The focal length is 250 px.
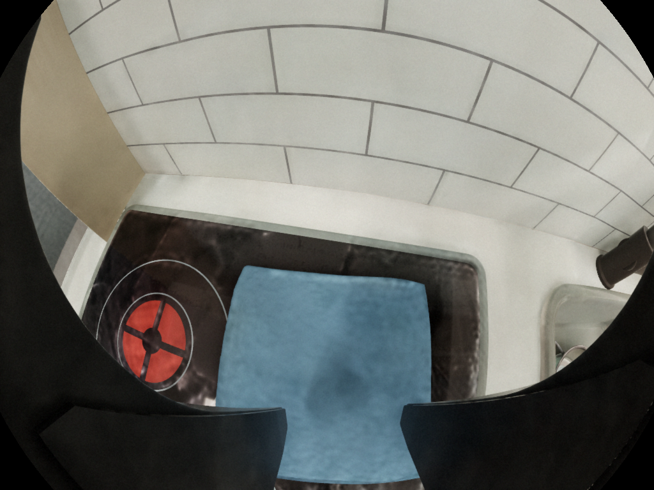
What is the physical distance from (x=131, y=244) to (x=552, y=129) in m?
0.28

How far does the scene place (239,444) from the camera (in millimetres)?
37

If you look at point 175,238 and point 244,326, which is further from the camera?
point 175,238

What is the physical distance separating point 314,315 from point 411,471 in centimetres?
9.8

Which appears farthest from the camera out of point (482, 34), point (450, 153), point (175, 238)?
point (175, 238)

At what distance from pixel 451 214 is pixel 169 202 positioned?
212mm

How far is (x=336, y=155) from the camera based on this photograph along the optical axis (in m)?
0.15

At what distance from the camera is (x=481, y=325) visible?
0.12 metres

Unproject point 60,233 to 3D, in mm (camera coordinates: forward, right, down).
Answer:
(173, -304, -13)

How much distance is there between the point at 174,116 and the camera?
129 mm

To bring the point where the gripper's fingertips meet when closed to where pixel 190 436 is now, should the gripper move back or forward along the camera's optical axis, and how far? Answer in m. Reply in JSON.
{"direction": "back", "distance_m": 0.059}

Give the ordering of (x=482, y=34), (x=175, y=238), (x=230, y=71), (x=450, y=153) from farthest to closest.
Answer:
(x=175, y=238) > (x=450, y=153) > (x=230, y=71) > (x=482, y=34)

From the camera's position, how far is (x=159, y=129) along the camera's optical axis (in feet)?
0.46

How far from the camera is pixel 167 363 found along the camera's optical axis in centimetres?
11.2

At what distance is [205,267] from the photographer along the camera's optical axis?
0.14 metres

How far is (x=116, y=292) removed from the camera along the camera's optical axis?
0.13 meters

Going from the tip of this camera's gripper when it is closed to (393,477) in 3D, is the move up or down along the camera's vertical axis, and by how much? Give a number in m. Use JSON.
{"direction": "down", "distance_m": 0.045}

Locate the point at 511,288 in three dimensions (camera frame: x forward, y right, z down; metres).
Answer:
(0.138, 0.126, 0.030)

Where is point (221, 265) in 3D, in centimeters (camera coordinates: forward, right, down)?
(14.2, -6.3, 1.2)

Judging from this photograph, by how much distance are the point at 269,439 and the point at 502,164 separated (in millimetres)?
172

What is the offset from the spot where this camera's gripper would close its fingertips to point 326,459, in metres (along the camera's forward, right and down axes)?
(0.005, -0.007, 0.031)

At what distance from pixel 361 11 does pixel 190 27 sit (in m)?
0.08

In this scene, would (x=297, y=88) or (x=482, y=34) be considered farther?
(x=297, y=88)

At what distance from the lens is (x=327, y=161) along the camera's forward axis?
152 millimetres

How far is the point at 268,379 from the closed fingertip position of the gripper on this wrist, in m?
0.04

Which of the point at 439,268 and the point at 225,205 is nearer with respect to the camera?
the point at 439,268

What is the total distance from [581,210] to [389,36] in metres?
0.19
